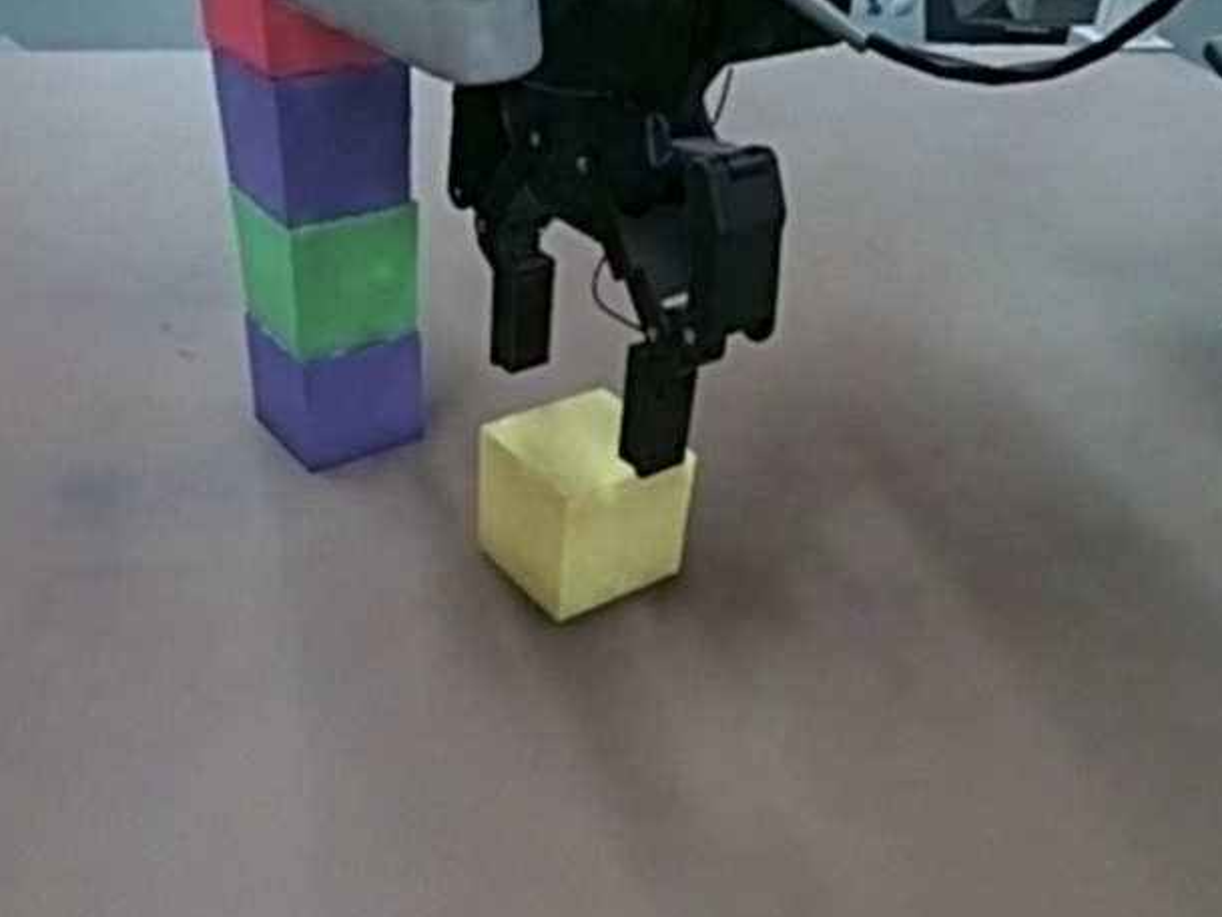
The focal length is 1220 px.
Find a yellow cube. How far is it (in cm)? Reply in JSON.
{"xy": [576, 540], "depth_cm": 45.5}
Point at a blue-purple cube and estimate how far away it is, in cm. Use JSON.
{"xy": [303, 400], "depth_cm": 53.2}
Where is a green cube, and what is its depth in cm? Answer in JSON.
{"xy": [374, 283], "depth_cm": 52.2}
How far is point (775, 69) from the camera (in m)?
1.084
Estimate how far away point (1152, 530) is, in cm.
53.3
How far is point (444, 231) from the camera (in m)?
0.780
